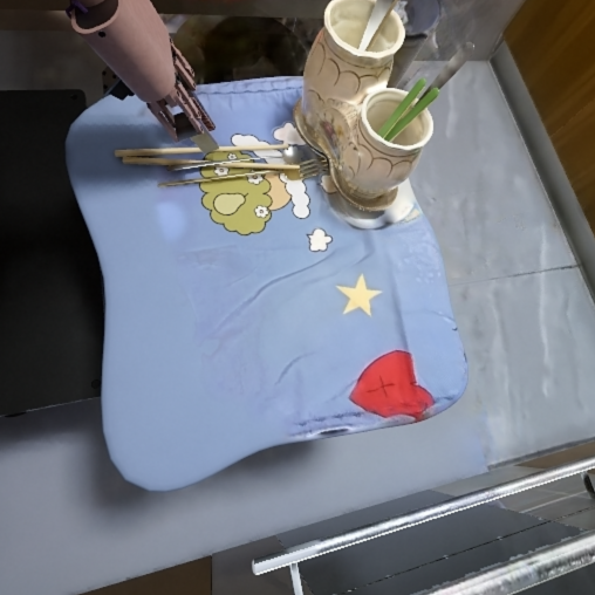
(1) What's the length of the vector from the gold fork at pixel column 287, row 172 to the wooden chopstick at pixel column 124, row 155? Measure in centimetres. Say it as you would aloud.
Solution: Twenty centimetres.
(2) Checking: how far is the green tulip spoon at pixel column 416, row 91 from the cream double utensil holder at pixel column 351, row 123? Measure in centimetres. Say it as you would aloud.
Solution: Seven centimetres.
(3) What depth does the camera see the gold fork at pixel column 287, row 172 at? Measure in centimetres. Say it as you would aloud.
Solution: Fifty-three centimetres.
